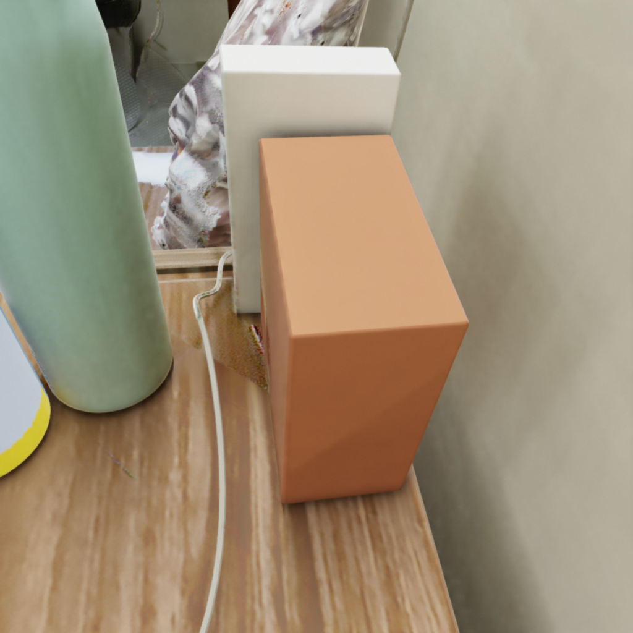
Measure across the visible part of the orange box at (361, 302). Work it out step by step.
Real size: about 13.8 cm
Edge pixels: (342, 136), (384, 492)
Apparent size = sqrt((384 - 342)^2 + (492 - 136)^2) = 358 px
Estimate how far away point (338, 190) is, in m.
0.194
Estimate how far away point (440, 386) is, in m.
0.182
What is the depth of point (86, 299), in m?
0.201
